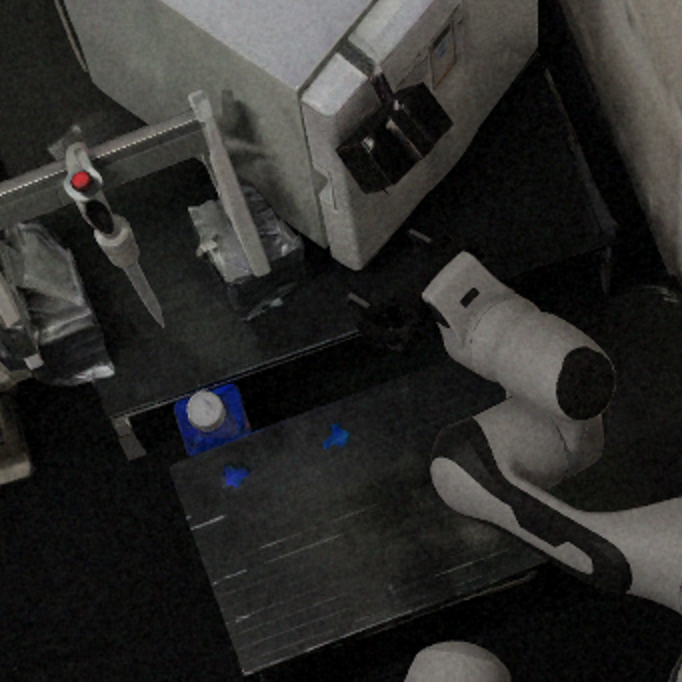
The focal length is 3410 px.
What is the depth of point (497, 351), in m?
3.31
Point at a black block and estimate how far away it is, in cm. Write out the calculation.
Pixel: (379, 167)
Edge pixels: (354, 179), (403, 134)
Apparent span = sqrt((403 - 354)^2 + (179 - 134)^2) = 67 px
Physical span ≈ 6.8 cm
Depth = focal length * physical span / apparent span = 3410 * 6.8 / 67 = 346.1 cm
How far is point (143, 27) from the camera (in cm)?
348.9
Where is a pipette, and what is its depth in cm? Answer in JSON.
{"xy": [101, 215], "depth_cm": 343.5}
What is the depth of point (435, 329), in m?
3.41
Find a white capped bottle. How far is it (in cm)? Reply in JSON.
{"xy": [233, 405], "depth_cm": 371.6}
